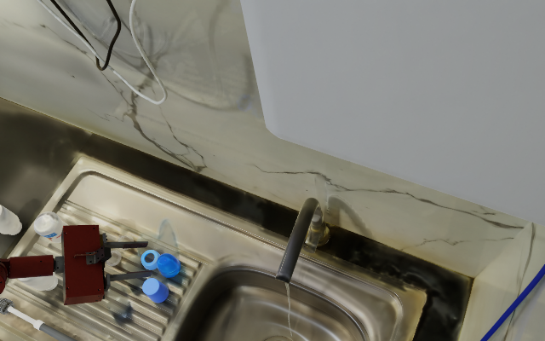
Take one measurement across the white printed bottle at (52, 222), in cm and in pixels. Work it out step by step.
Physical size ≈ 5.5 cm
Edge pixels: (44, 236), (57, 215)
Size in pixels = √((57 − 44)² + (236 − 215)²) = 25 px
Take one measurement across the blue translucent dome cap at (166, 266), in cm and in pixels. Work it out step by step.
Physical size ≈ 4.5 cm
Edge pixels: (161, 272), (175, 257)
Size in pixels = √((175 − 161)² + (272 − 257)²) = 21 px
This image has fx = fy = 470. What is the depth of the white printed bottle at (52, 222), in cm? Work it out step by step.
Depth = focal length × physical size / size in pixels = 470 × 5.5 / 25 = 103.4 cm
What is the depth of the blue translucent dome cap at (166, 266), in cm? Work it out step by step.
Depth = focal length × physical size / size in pixels = 470 × 4.5 / 21 = 100.7 cm
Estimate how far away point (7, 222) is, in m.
1.10
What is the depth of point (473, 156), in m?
0.40
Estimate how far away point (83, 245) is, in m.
1.01
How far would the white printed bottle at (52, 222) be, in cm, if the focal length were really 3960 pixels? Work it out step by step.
Depth = focal length × physical size / size in pixels = 3960 × 5.5 / 25 = 871.2 cm
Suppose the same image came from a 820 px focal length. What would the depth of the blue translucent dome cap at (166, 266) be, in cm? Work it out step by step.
Depth = focal length × physical size / size in pixels = 820 × 4.5 / 21 = 175.7 cm
